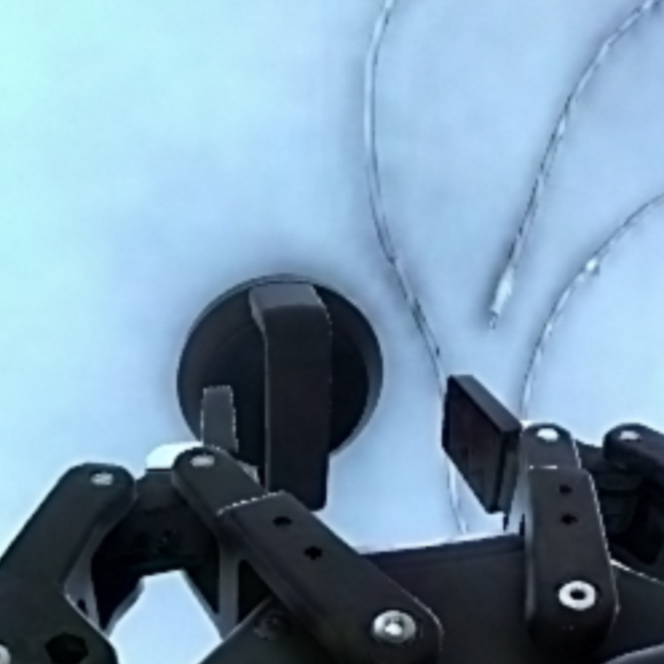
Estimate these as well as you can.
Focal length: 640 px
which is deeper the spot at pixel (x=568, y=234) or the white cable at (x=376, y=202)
the spot at pixel (x=568, y=234)

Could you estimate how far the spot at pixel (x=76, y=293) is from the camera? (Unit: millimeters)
221 mm

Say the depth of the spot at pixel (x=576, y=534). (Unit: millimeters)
91 mm

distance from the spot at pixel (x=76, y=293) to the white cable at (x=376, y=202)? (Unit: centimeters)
11.3 cm

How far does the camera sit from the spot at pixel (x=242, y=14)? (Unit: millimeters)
205 mm

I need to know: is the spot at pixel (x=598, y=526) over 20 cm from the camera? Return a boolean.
false

